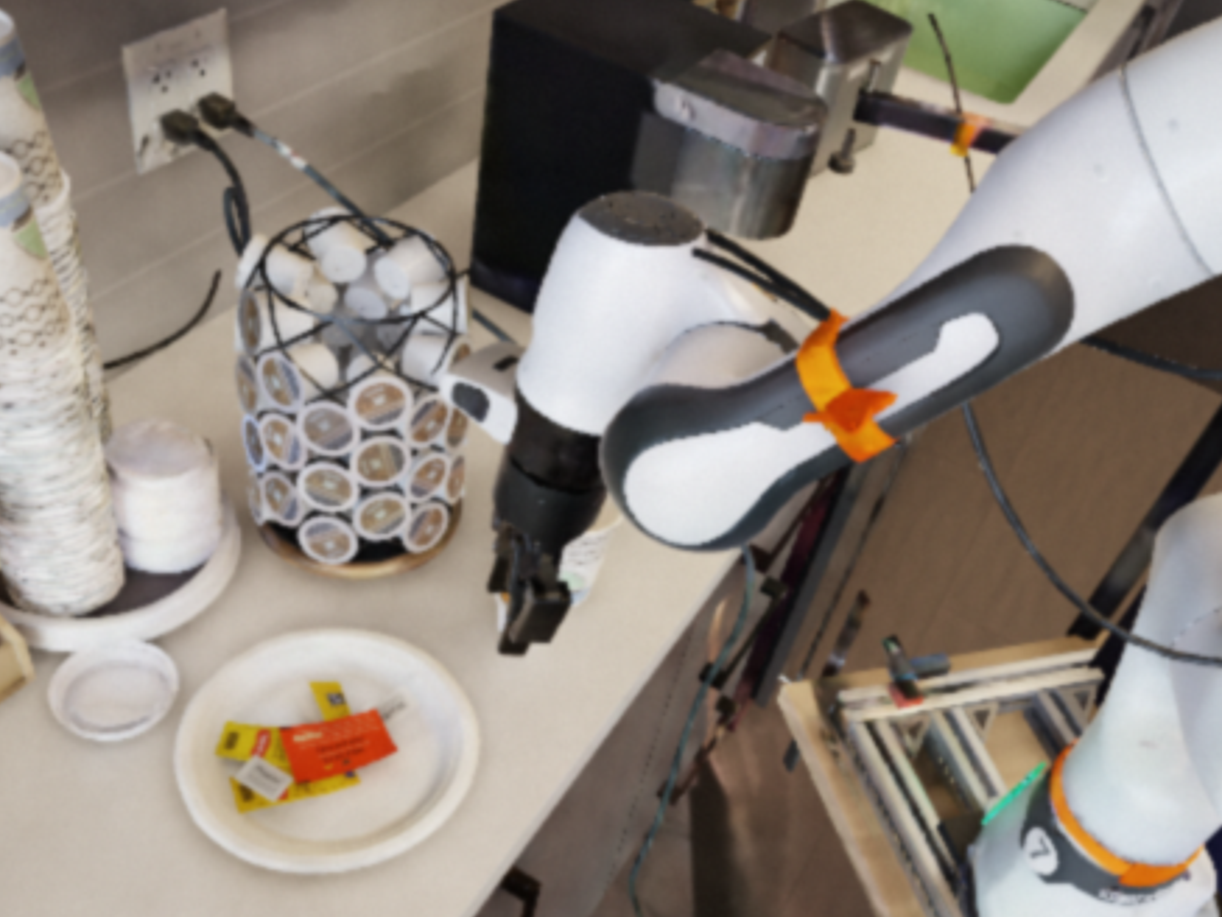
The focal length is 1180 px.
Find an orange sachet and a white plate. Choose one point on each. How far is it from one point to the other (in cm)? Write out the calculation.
Orange sachet: pixel (334, 742), depth: about 92.9 cm
White plate: pixel (395, 814), depth: about 90.6 cm
Gap across the image: about 7.5 cm
Depth gap = 92.9 - 90.6 = 2.3 cm
Distance = sqrt(gap across the image^2 + depth gap^2) = sqrt(7.5^2 + 2.3^2) = 7.8 cm
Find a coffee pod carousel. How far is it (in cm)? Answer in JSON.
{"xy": [295, 406], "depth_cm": 91.6}
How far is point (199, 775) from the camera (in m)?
0.877
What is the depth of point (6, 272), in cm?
73.2
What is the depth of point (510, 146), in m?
1.252
